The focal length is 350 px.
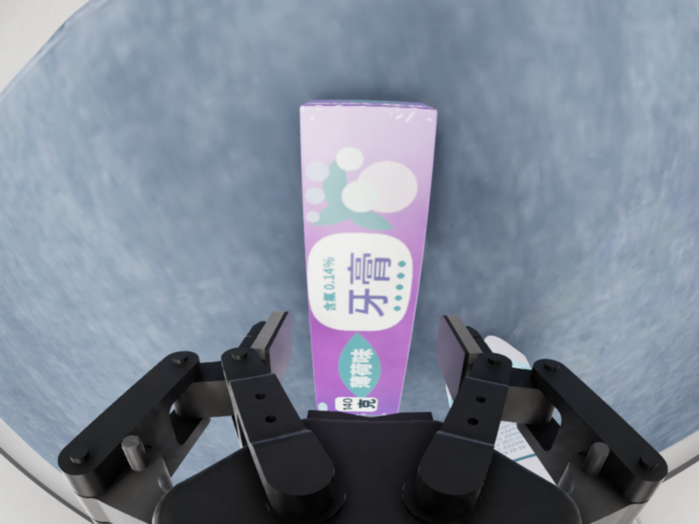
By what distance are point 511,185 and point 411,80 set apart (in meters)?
0.077

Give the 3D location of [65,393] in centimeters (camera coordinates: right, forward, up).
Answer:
(-33.1, 29.7, -15.3)

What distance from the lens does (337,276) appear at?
163 mm

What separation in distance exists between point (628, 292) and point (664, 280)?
4.2 cm

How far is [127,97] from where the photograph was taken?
0.152 m

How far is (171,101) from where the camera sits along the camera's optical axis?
15.5cm

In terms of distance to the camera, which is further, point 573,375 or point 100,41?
point 100,41

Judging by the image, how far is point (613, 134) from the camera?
0.154 m

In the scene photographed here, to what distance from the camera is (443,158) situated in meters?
0.169

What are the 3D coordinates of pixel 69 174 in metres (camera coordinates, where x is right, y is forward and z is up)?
(-0.180, 0.173, 0.057)

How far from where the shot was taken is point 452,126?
0.527 ft

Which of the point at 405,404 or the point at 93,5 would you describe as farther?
the point at 405,404

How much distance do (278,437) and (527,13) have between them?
197 mm

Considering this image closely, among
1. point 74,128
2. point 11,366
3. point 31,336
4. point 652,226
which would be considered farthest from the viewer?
point 11,366

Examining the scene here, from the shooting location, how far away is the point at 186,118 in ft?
0.524

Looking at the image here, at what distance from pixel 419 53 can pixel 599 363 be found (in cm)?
28.1

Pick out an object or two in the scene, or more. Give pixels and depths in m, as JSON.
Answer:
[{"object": "purple toothpaste box", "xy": [359, 301], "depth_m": 0.169}]

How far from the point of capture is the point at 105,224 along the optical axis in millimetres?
191
